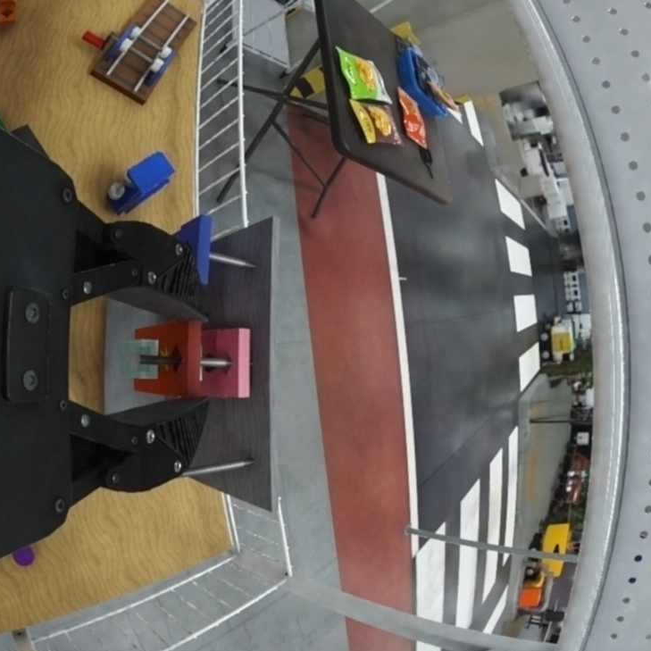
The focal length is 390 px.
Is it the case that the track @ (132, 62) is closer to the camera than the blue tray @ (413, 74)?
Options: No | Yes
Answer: Yes
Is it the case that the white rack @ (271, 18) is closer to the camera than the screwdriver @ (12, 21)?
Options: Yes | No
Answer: No
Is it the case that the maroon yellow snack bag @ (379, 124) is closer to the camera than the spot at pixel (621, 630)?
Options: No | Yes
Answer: No
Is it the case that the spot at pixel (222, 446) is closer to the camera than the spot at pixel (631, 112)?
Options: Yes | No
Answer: No
